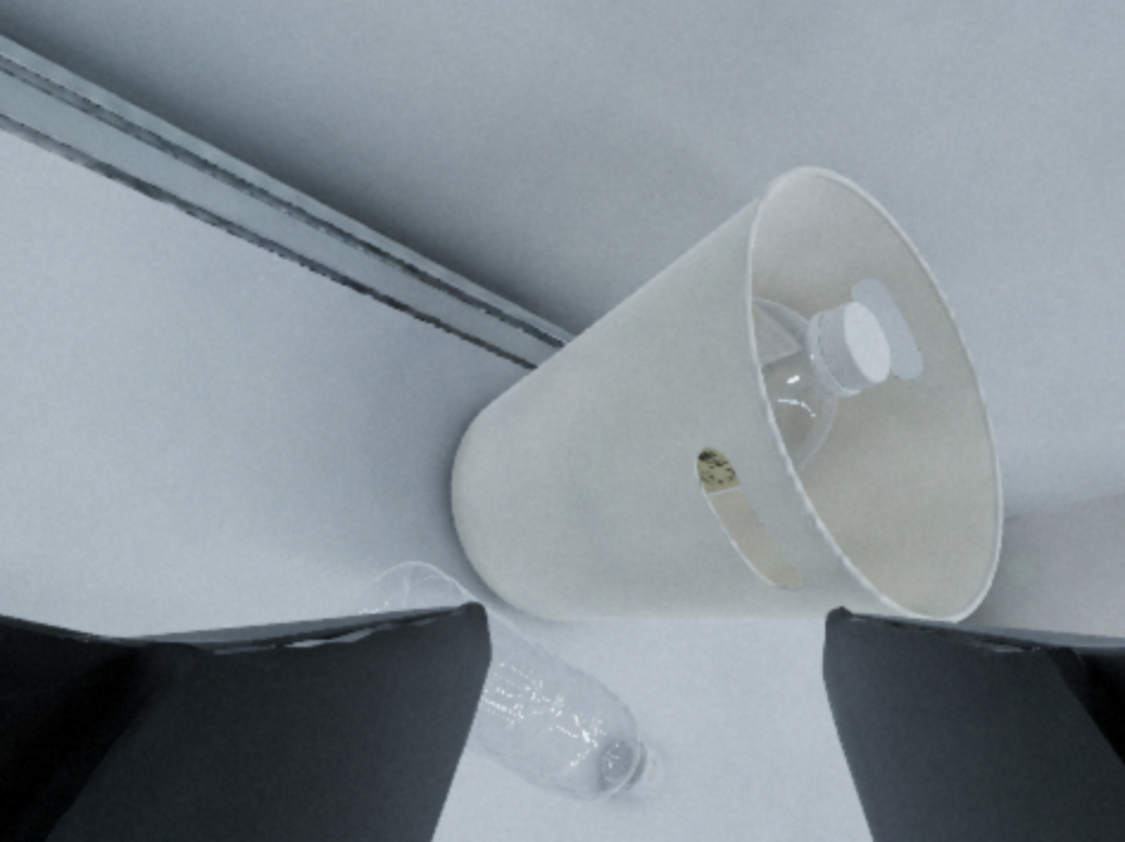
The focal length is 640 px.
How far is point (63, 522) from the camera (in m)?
0.266
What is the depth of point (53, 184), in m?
0.294
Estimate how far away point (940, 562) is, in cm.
30.2
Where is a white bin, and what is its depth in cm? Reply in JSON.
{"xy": [581, 493], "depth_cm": 28.0}
